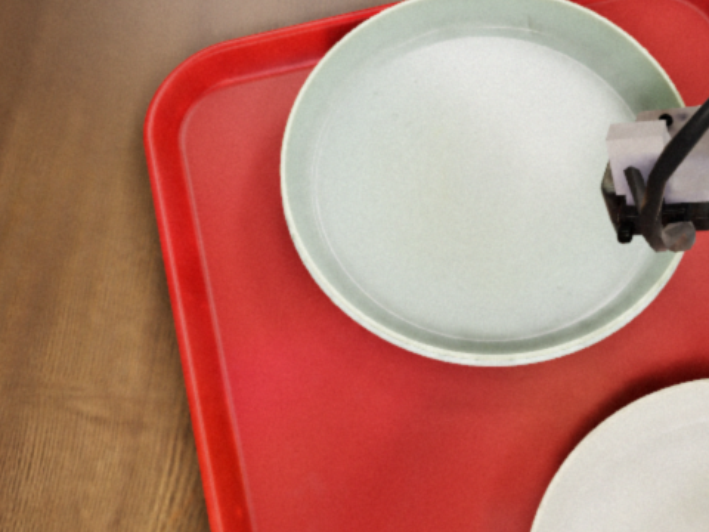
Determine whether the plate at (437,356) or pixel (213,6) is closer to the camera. plate at (437,356)
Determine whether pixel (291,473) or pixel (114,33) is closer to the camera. pixel (291,473)
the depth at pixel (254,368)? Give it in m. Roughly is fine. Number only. 0.52
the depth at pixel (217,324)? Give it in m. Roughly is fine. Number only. 0.53
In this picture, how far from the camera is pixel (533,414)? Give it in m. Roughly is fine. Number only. 0.51
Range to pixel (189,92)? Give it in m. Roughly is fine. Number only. 0.58
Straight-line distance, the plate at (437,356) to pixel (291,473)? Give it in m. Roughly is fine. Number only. 0.08
